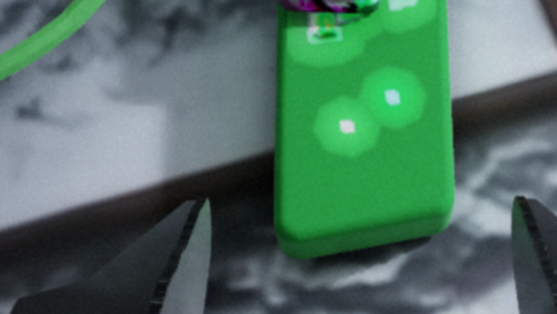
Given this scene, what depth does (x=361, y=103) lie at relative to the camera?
0.187 m

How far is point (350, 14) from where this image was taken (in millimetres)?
192

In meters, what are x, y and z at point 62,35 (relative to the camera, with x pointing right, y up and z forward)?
(-0.031, 0.018, 0.202)

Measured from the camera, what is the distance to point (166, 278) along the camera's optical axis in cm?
12.6

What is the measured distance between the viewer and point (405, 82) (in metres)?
0.188

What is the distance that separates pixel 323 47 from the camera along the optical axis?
190mm

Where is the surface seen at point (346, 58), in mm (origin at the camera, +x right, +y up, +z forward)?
(9, 14, 190)

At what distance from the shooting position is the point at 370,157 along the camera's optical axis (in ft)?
0.605

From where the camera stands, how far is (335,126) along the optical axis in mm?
186

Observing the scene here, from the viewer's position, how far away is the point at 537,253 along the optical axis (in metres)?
0.131

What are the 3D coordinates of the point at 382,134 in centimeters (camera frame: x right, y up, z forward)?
(1.4, 0.3, 18.5)

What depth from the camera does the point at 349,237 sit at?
7.23 inches
